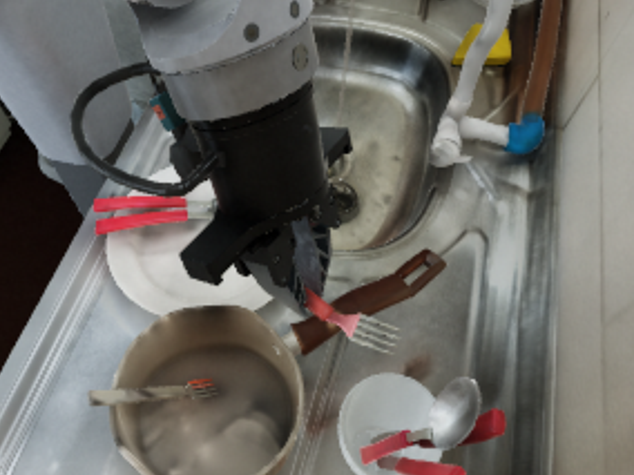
From the beige saucepan at (x=237, y=453) to pixel (x=373, y=311) it is 19.3 cm.
The camera sees the red handled fork at (x=324, y=313) at a depth of 34.3 cm.
The red handled spoon at (x=445, y=433) and the red handled fork at (x=324, y=313) sit about 12.2 cm from each other.
Relative to the camera, the red handled spoon at (x=445, y=433) sits at a depth of 34.8 cm.
The camera is separated from pixel (x=233, y=68) by 22.1 cm.
Pixel (x=548, y=413) sits 47.6 cm from the camera.
